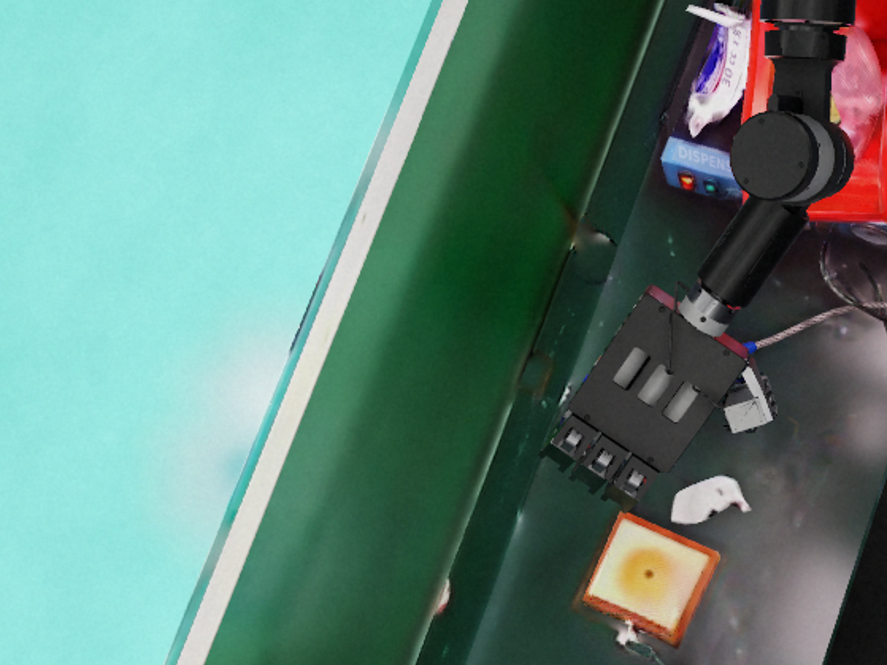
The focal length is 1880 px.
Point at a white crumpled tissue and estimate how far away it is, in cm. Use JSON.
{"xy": [716, 497], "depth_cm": 179.2}
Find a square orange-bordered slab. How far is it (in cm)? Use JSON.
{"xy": [645, 595], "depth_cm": 176.8}
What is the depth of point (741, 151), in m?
1.398
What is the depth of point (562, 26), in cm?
195.9
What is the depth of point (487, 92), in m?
1.948
